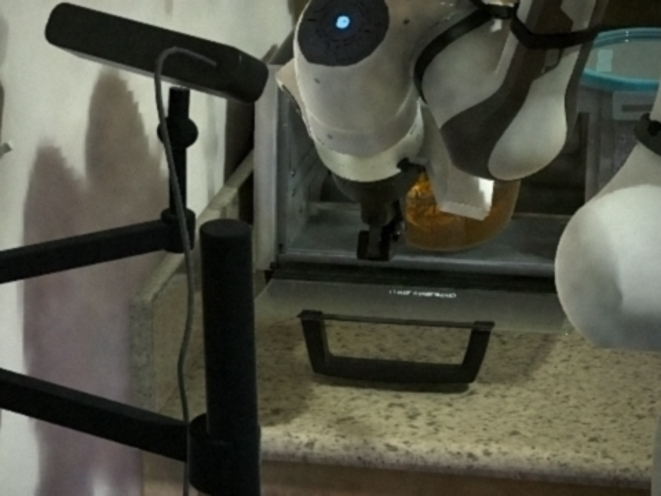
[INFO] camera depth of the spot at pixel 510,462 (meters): 2.2
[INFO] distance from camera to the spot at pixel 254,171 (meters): 2.4
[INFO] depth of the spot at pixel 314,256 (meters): 2.4
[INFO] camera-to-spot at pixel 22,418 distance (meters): 1.9
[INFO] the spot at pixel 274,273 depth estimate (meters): 2.4
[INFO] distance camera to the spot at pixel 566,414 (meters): 2.2
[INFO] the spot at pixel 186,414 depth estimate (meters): 1.7
